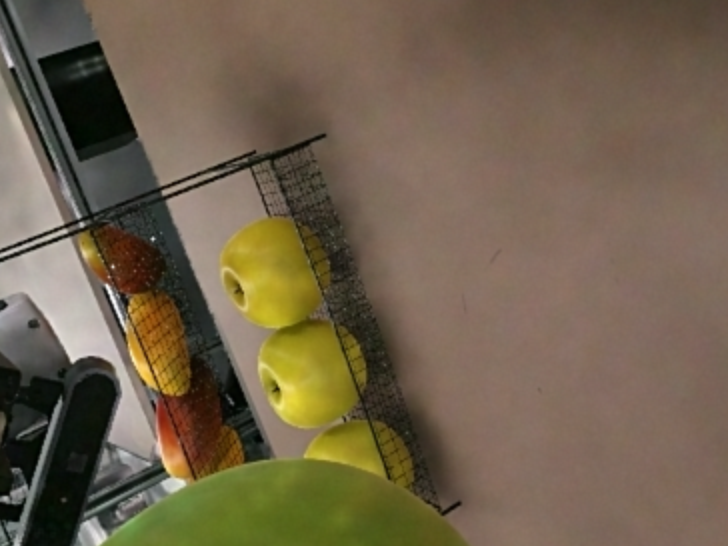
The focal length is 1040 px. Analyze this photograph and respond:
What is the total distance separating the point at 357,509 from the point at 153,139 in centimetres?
133.5

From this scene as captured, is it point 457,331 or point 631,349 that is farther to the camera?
point 457,331

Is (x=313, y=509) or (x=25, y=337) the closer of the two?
(x=313, y=509)

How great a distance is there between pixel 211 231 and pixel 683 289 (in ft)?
2.71

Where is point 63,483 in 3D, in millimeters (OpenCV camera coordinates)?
(-155, 108, 538)

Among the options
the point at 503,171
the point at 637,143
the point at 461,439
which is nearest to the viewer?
the point at 637,143

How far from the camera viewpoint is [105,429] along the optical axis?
54.0 centimetres

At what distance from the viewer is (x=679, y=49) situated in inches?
23.24

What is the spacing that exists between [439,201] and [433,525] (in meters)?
0.72

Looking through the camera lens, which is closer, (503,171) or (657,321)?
(657,321)

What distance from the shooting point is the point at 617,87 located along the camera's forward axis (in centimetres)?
64.3

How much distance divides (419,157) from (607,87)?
0.800ft

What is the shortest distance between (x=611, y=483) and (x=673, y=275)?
0.736ft

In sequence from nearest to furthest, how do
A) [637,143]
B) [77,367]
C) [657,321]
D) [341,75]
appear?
[77,367] < [637,143] < [657,321] < [341,75]

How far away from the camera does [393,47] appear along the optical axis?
83.5 cm

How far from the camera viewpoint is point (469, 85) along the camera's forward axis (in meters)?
0.77

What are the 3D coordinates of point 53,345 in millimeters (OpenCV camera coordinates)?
(-169, 39, 563)

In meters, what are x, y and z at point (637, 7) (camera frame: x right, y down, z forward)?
(0.158, -0.154, 0.603)

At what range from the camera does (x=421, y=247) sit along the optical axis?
3.044 ft

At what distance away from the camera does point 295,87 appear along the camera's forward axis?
1.01 meters

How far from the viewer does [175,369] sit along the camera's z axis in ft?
3.34

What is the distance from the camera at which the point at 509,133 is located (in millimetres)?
753

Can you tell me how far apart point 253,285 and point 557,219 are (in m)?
0.36
